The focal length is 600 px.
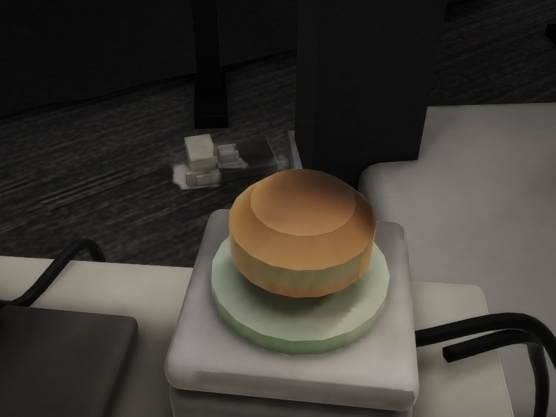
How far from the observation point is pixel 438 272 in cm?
62.7

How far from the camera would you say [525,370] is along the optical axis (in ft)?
1.76

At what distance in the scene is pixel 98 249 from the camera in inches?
10.14

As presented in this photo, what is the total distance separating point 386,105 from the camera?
72.0 centimetres

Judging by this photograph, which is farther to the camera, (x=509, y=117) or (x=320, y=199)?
(x=509, y=117)

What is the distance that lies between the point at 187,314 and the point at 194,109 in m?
1.11

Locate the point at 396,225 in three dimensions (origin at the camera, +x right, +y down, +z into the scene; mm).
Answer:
(39, 5, 200)

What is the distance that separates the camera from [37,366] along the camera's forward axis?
197 millimetres

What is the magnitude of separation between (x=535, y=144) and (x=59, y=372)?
2.485 ft

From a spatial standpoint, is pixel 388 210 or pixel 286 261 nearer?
pixel 286 261

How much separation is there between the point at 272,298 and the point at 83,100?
4.167 feet

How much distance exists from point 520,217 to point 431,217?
104mm

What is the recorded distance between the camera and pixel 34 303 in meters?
0.23

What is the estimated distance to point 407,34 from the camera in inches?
26.12

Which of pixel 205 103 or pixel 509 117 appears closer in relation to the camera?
pixel 509 117

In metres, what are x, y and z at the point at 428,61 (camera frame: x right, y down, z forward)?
(0.174, -0.170, 0.689)

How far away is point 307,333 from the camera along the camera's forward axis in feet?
0.52
